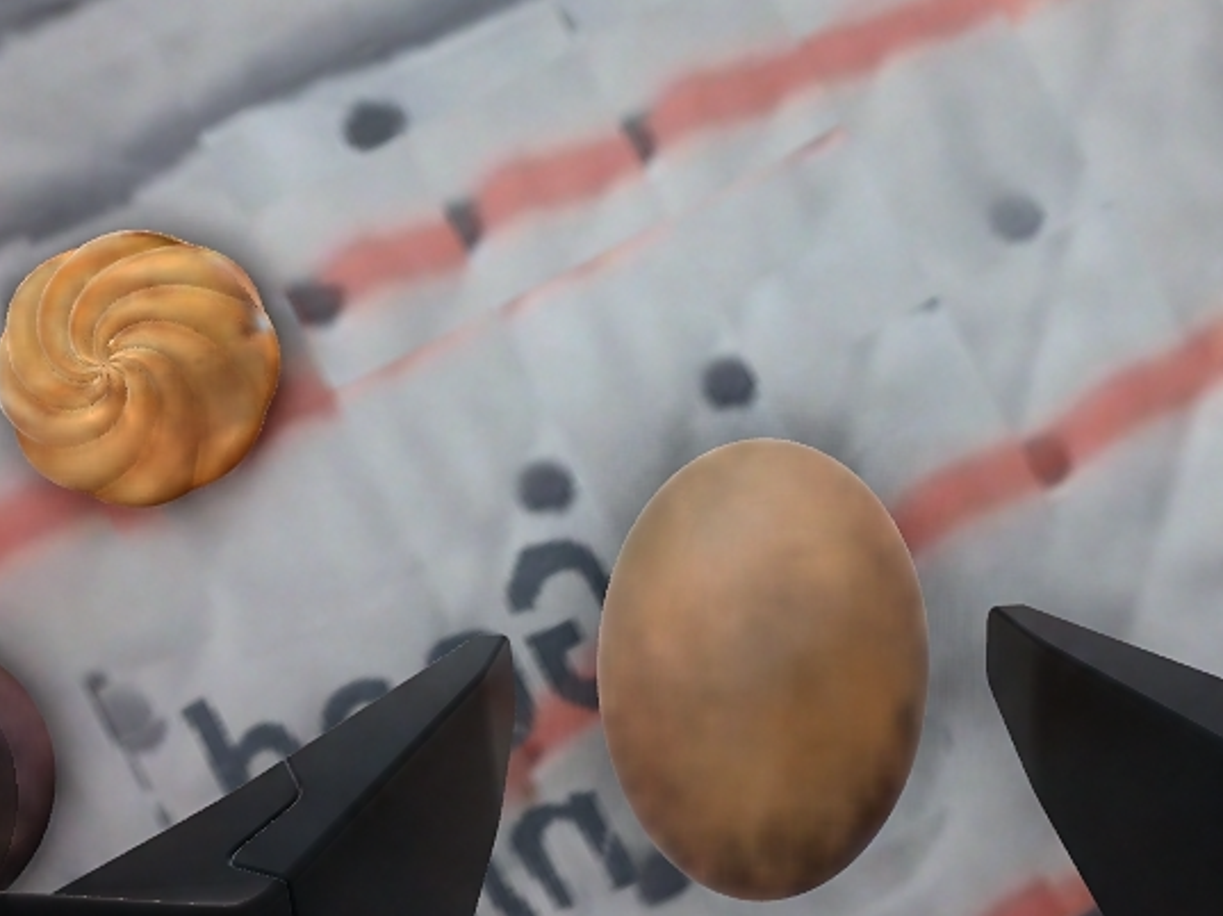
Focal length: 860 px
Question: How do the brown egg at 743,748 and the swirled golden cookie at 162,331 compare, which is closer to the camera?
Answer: brown egg

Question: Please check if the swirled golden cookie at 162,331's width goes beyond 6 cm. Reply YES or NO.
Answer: NO

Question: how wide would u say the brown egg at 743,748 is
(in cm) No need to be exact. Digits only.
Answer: 4

